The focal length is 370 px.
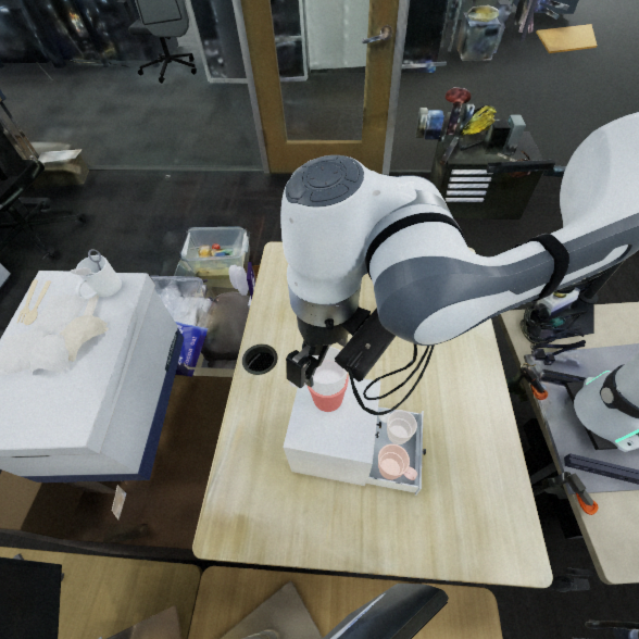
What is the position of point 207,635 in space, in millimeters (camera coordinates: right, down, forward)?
(-236, 664, 767)

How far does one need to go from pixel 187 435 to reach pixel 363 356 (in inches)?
39.81

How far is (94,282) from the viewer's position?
0.917 meters

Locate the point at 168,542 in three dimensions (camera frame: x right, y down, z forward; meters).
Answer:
(-0.429, 0.637, 1.048)

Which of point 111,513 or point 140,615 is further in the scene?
point 111,513

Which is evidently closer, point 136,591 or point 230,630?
point 230,630

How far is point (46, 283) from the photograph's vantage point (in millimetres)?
1007

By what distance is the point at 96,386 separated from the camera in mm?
814

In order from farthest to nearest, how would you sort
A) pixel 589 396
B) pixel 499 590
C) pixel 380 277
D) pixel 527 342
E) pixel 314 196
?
1. pixel 499 590
2. pixel 527 342
3. pixel 589 396
4. pixel 380 277
5. pixel 314 196

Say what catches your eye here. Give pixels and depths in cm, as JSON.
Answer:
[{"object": "translucent mug", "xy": [408, 424], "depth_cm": 81.3}, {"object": "pink cup", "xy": [390, 459], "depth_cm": 79.7}, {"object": "coral-red cup", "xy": [327, 402], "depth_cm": 65.5}]

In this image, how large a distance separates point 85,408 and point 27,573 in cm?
29.6

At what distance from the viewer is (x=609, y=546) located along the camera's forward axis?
0.771 m

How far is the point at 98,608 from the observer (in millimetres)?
803

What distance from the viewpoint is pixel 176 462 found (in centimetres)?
118.6

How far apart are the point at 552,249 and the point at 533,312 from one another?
945 mm

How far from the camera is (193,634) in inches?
30.27

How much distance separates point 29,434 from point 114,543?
0.513m

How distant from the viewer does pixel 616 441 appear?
843 millimetres
